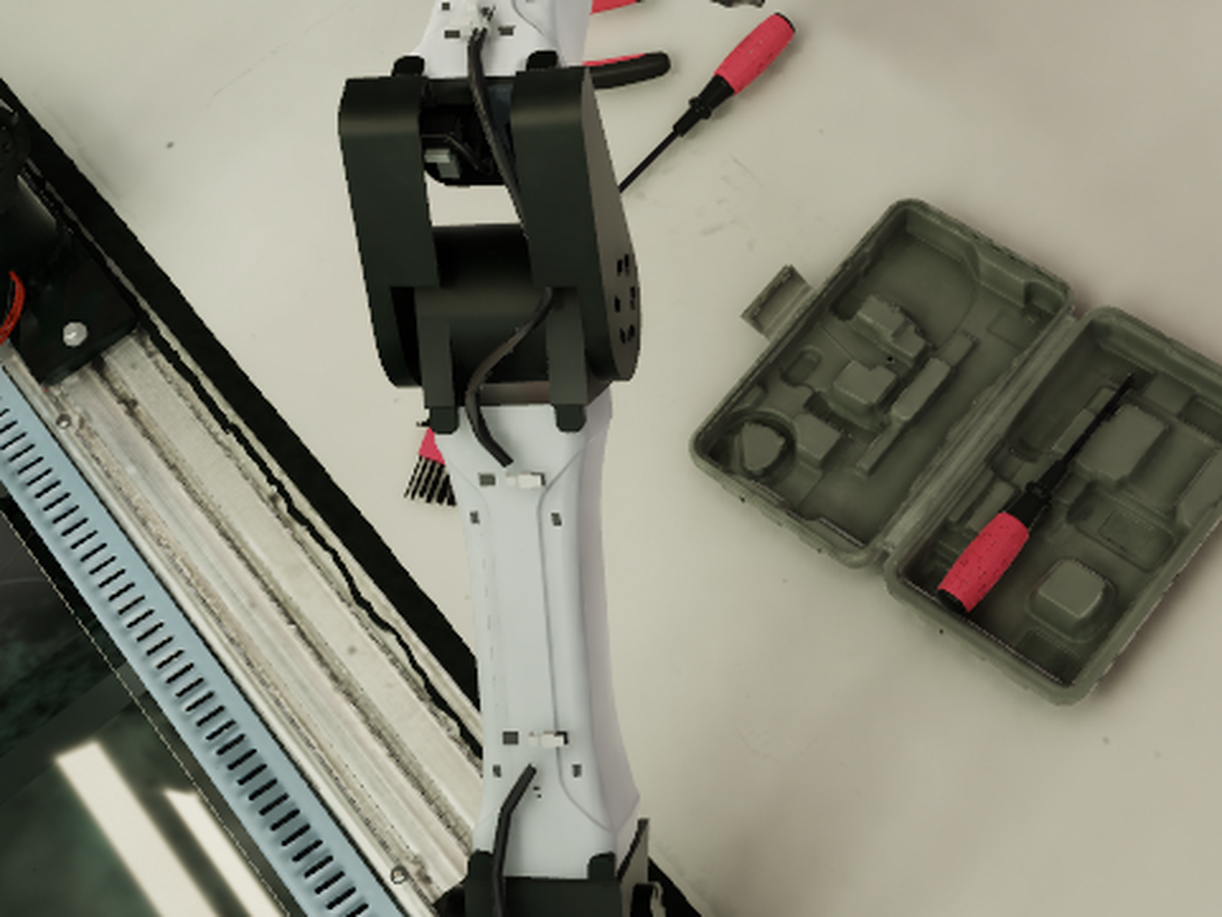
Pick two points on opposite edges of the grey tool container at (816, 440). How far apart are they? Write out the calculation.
Physical size ≈ 27.0 cm
Edge pixels: (766, 287), (1184, 566)
Apparent size = √((1184 - 766)² + (566 - 287)²) = 503 px
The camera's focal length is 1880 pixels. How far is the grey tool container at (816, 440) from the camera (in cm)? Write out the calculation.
Distance from the camera = focal length × physical size / apparent size = 1880 × 27.0 / 503 = 100.9 cm
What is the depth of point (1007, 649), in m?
0.925
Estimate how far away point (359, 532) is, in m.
1.031
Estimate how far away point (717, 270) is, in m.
1.076
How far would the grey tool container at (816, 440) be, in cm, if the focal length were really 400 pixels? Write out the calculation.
Distance from the camera = focal length × physical size / apparent size = 400 × 27.0 / 503 = 21.5 cm
